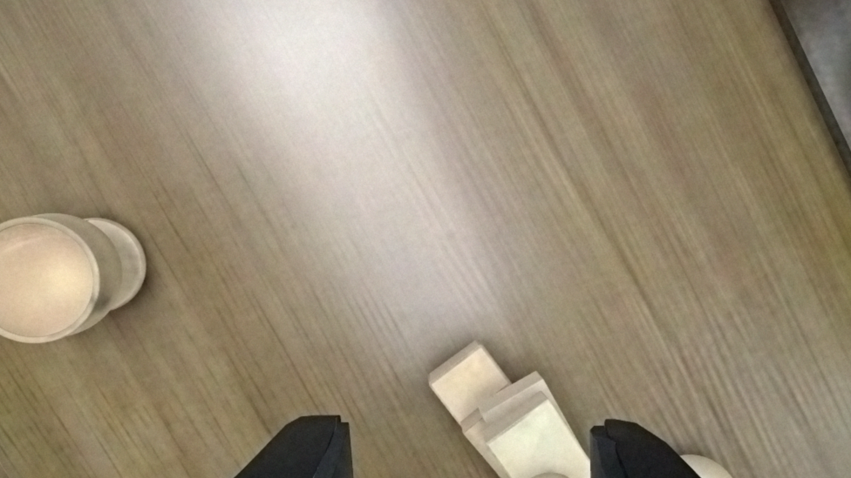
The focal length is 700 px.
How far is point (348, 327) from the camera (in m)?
0.324
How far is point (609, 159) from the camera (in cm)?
33.1
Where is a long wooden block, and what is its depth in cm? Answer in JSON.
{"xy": [476, 366], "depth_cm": 31.6}
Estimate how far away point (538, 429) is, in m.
0.276
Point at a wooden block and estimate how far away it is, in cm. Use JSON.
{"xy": [542, 439], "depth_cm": 27.6}
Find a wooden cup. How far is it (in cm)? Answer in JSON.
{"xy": [25, 277], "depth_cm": 27.6}
